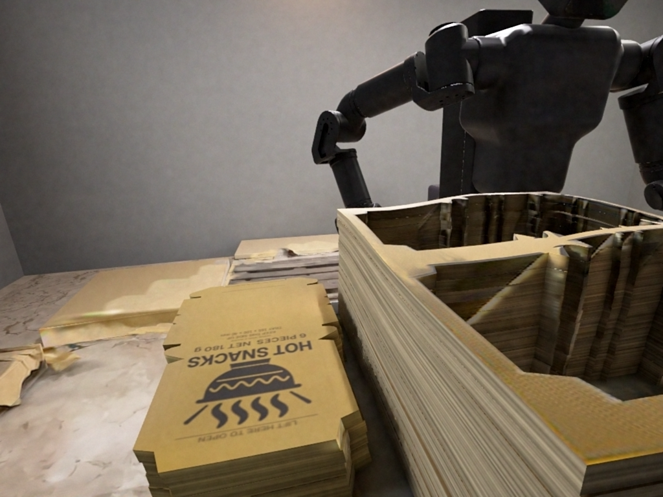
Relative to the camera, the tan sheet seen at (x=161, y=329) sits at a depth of two hundred centimetres.
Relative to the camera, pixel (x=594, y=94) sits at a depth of seventy-four centimetres.
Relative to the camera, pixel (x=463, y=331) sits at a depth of twenty-three centimetres.
